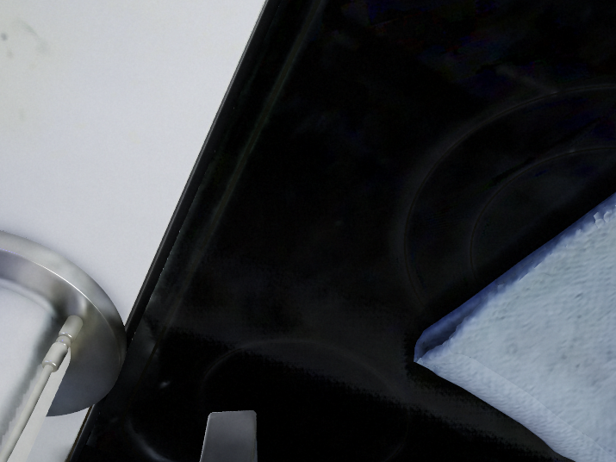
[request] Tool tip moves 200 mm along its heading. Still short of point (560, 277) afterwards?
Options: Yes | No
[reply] Yes
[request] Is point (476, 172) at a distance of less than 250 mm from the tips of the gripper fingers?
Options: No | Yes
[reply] No
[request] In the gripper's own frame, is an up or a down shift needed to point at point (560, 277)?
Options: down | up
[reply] down
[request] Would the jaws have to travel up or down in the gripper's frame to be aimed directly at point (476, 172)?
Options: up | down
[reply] down
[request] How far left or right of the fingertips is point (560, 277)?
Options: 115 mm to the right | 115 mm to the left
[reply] 115 mm to the right
